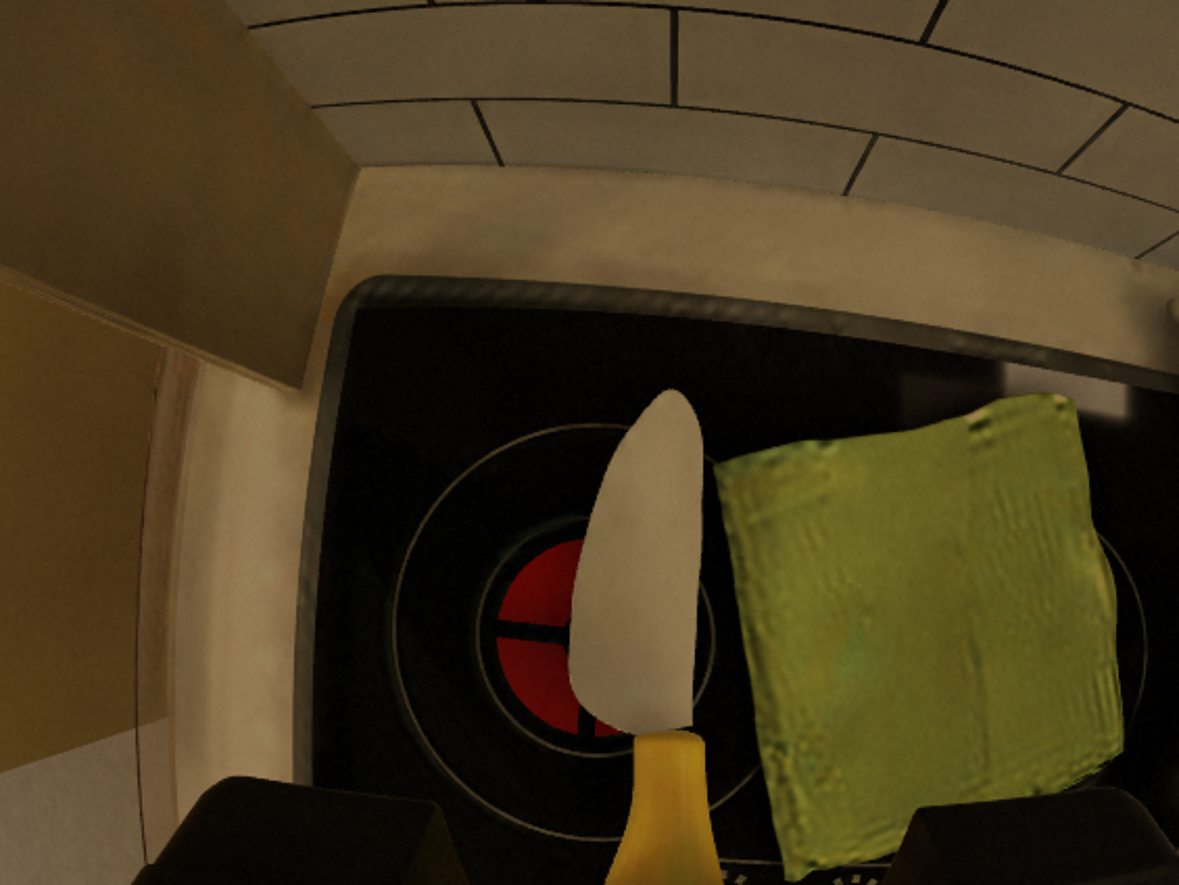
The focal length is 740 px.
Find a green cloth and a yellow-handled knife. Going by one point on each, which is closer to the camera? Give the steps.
Green cloth: pixel (873, 581), depth ≈ 17.6 cm
Yellow-handled knife: pixel (662, 531), depth ≈ 14.9 cm
Depths: 14.9 < 17.6
Closer: yellow-handled knife
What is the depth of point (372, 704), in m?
0.179
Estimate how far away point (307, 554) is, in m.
0.180
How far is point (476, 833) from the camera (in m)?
0.179
